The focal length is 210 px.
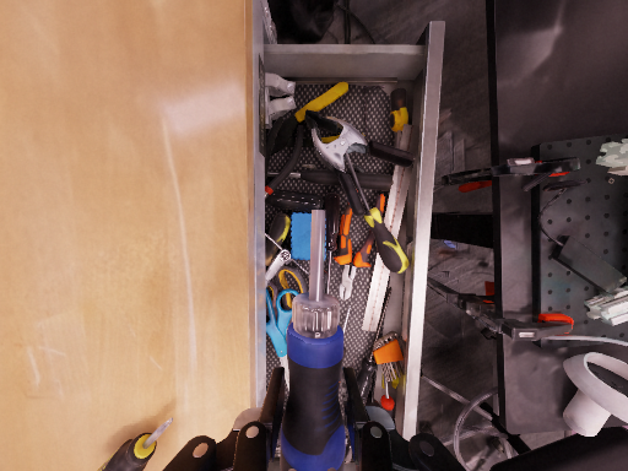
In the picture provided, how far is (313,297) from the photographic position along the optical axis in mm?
118

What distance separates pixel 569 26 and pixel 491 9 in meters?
0.106

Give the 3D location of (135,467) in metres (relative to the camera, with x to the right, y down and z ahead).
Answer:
(-0.162, 0.211, 0.189)

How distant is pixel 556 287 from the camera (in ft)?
0.992

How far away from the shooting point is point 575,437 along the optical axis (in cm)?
65.2

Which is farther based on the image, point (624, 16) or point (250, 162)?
point (624, 16)

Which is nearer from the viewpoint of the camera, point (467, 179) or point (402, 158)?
point (402, 158)

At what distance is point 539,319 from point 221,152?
473 millimetres

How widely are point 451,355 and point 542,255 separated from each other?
1113 millimetres

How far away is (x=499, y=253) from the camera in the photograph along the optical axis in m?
0.314

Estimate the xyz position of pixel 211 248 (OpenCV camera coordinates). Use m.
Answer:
(-0.094, 0.012, 0.191)

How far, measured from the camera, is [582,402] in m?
0.309

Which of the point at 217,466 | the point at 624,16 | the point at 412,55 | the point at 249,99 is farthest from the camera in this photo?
the point at 624,16

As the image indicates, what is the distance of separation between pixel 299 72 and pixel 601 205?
45.4cm

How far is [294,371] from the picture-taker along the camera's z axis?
11.2 cm

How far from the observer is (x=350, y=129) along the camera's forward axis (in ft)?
0.861

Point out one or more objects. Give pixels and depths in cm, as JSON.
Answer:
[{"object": "hand controller", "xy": [590, 378], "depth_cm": 27.4}, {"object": "blue screwdriver", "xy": [315, 350], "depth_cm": 10.6}]

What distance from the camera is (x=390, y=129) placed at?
294 millimetres
